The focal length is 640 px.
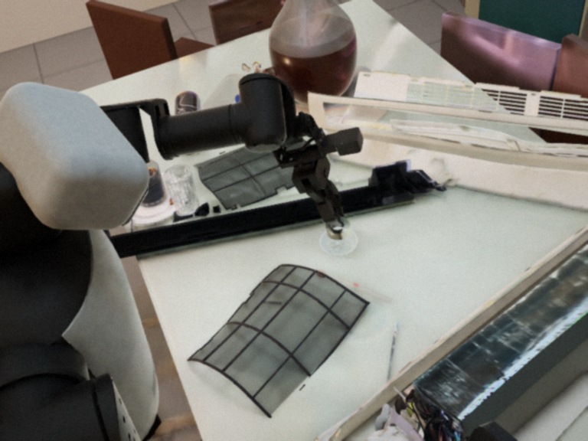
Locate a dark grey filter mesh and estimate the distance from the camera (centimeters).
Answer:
(282,343), 119.8 centimeters

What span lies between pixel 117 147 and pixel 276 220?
0.860 m

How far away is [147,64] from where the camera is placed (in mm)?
2369

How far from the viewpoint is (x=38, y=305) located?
23.61 inches

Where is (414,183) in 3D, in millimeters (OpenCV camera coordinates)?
(281, -87, 1486)

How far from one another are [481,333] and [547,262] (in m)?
0.283

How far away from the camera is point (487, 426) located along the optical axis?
627 mm

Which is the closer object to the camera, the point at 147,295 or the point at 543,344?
the point at 543,344

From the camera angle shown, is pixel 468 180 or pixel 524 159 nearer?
pixel 524 159

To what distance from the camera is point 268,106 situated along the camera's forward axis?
111.6 centimetres

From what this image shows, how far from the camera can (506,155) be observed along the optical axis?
53.23 inches

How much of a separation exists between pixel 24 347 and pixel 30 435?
0.089 m

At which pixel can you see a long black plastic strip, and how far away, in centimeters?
(123,243), 145.2 centimeters

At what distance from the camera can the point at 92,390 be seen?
553 mm

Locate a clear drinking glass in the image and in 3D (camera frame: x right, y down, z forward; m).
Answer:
(185, 194), at (-0.248, -0.059, 1.461)

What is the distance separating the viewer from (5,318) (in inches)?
23.21

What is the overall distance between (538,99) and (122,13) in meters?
1.462

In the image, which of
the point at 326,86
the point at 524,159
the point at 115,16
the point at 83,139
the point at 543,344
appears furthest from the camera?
the point at 115,16

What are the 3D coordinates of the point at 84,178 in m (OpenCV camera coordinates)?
(-0.187, -0.038, 0.571)

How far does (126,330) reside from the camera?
2.310 ft

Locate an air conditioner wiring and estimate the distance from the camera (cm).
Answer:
(417, 437), 95.5 cm
